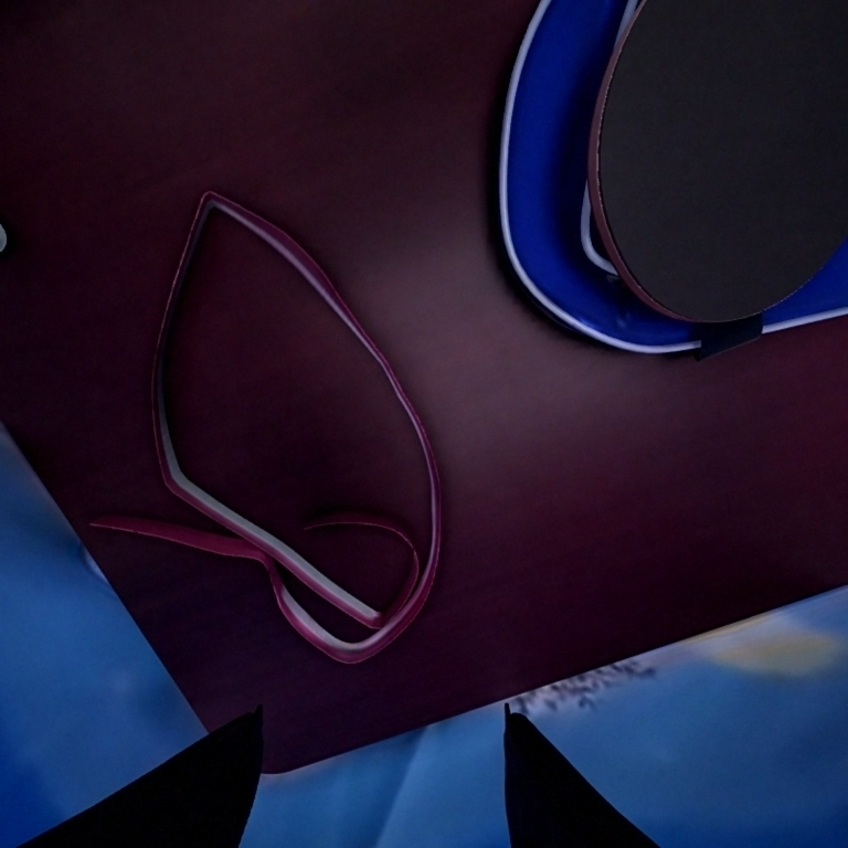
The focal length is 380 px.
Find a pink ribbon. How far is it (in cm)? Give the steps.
Position in the image: (266, 544)
Opposite edges: (154, 359), (440, 516)
Span in pixels = √((440 − 154)² + (516 − 359)²) = 326 px
Actual span ≈ 21.2 cm
Depth = focal length × actual span ÷ span in pixels = 380 × 21.2 ÷ 326 = 24.7 cm
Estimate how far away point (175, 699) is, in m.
0.329
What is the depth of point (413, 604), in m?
0.273
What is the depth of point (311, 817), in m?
0.293
